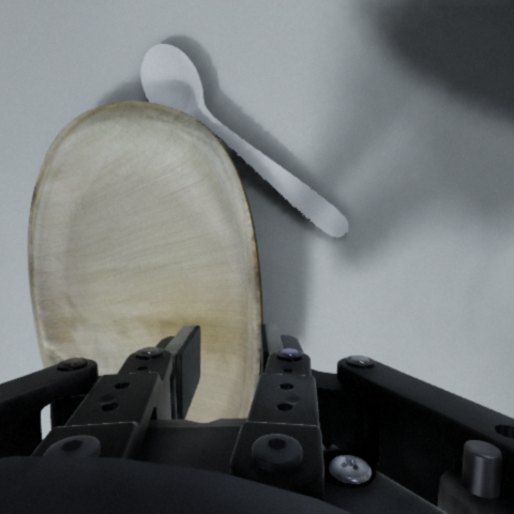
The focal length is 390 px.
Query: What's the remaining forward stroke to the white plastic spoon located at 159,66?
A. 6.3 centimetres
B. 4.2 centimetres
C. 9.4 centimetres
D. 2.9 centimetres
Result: C. 9.4 centimetres
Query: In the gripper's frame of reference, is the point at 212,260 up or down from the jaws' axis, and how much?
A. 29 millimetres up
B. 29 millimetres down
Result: A. 29 millimetres up
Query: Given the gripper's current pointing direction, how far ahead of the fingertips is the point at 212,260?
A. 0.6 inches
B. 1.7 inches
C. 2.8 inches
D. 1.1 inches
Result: C. 2.8 inches
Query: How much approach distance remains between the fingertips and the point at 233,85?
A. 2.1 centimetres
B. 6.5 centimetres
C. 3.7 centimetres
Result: B. 6.5 centimetres
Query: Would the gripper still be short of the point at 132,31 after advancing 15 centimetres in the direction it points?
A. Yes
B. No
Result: B. No
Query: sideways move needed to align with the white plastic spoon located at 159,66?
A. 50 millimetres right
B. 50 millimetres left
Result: B. 50 millimetres left
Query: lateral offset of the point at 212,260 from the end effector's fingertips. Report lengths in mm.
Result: 15 millimetres left
